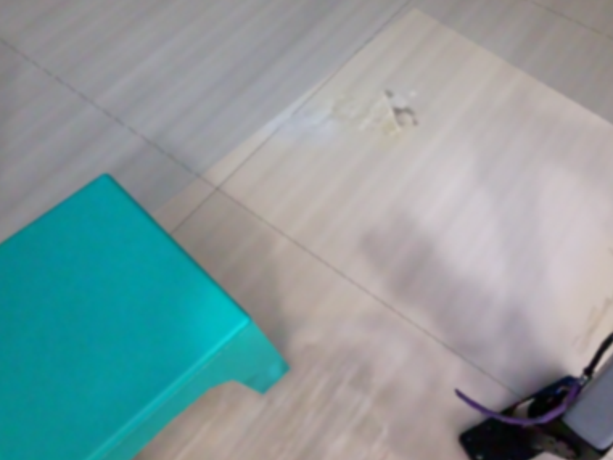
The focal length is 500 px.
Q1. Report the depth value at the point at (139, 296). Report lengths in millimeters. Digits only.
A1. 553

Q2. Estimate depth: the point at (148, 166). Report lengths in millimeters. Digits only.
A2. 906

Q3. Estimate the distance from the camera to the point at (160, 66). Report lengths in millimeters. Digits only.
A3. 1032

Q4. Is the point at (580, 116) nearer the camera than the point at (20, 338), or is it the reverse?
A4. point at (20, 338)

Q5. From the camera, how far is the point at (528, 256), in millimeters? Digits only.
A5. 843

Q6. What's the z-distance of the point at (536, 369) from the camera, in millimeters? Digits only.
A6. 746

